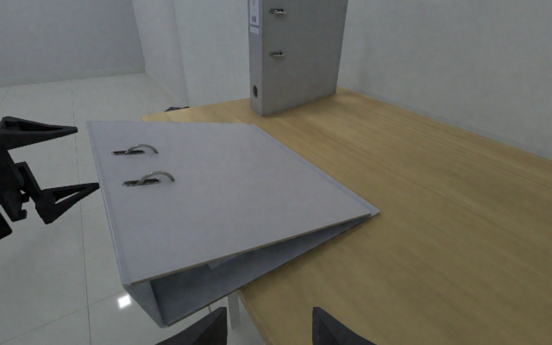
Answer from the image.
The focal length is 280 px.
Input: Where is the grey lever arch binder near [232, 191] left-right relative to the gripper fingers, and how far?
A: right by 5.0 centimetres
B: left by 5.0 centimetres
Output: B
Input: can u tell if point [69, 203] is left or right of gripper
A: left
B: right
Output: A
Input: Which way should I jog the tool to line it up with point [132, 279], left or right?
A: left
B: right
Output: A
